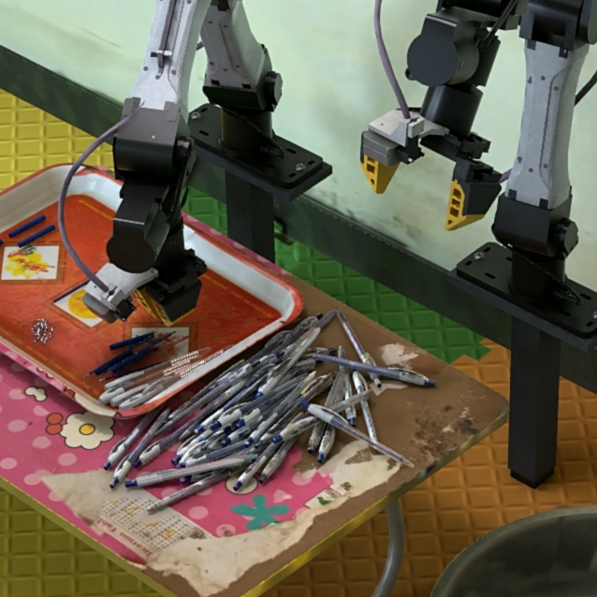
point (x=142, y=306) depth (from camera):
3.91m
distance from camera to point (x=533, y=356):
3.93m
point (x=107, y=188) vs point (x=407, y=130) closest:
point (x=407, y=130)
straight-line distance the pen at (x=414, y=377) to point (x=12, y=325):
0.48m
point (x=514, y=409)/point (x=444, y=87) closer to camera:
point (x=444, y=87)
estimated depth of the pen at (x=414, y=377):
3.78m
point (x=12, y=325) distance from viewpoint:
3.88m
